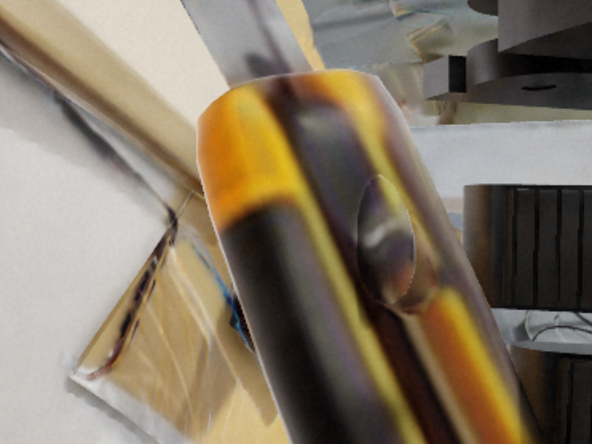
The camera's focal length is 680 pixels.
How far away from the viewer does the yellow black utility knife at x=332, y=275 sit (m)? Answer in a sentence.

Along the camera's viewing axis, the yellow black utility knife at x=332, y=275 is 0.10 m out.

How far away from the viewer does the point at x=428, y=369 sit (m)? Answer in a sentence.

Along the camera's viewing axis, the point at x=428, y=369 is 0.10 m out.

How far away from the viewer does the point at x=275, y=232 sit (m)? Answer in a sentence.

Along the camera's viewing axis, the point at x=275, y=232 is 0.10 m out.

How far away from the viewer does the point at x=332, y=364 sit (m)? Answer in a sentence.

Along the camera's viewing axis, the point at x=332, y=364 is 0.09 m out.

